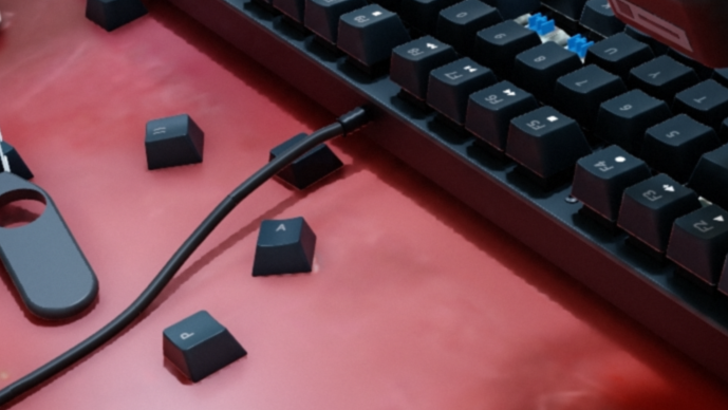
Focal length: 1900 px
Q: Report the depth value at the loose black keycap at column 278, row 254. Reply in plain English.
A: Maybe 56.0cm.
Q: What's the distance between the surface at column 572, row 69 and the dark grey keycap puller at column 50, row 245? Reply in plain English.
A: Approximately 16.7cm.
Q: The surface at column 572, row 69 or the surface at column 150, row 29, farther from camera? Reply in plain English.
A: The surface at column 150, row 29 is further away.
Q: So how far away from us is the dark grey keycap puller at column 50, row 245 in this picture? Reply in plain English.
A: Roughly 57.8cm from the viewpoint.
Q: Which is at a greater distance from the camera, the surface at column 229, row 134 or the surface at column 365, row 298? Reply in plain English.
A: The more distant is the surface at column 229, row 134.
